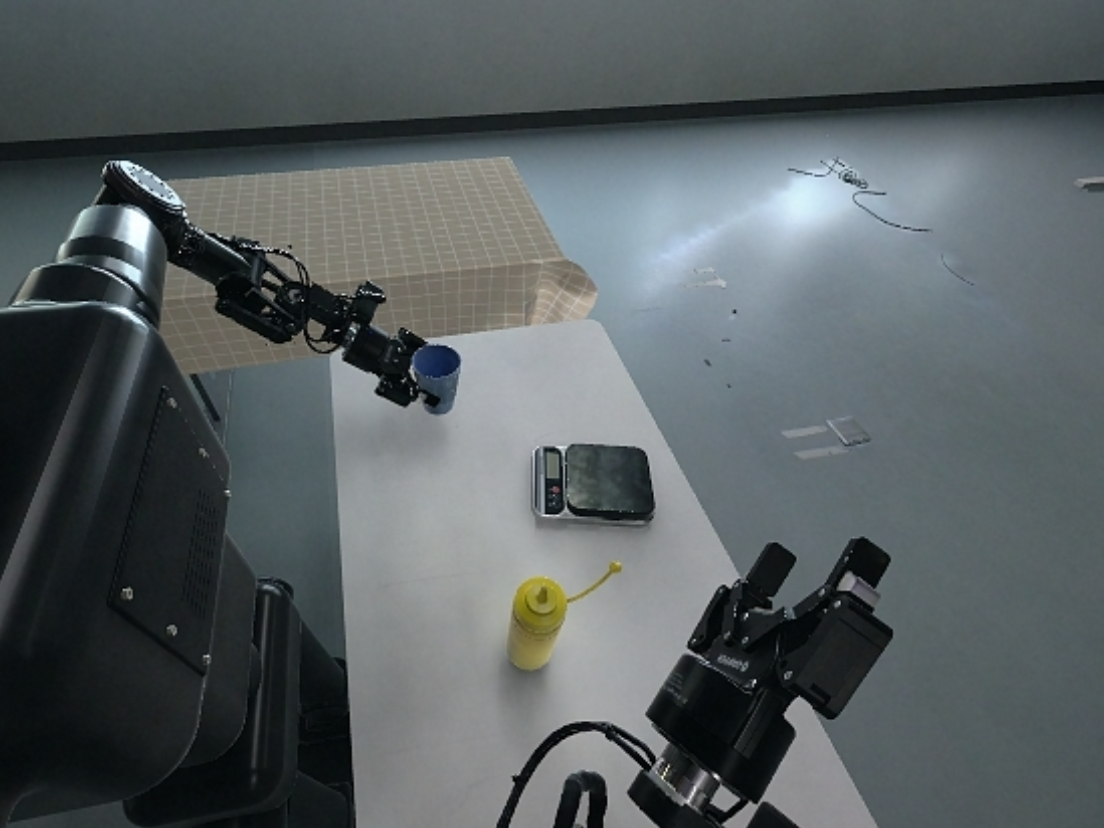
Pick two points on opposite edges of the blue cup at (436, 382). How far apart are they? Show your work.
True span ≈ 12.3 cm
Edge pixels: (436, 344), (436, 416)
Span in the image = 416 − 344 = 72 px
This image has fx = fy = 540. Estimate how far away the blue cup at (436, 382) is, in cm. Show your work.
Depth = focal length × true span / span in the image = 540 × 12.3 / 72 = 92.2 cm
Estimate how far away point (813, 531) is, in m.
1.75
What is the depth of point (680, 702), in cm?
32.8
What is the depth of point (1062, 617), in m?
1.59
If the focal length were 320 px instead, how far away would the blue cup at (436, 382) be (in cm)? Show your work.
Depth = focal length × true span / span in the image = 320 × 12.3 / 72 = 54.7 cm
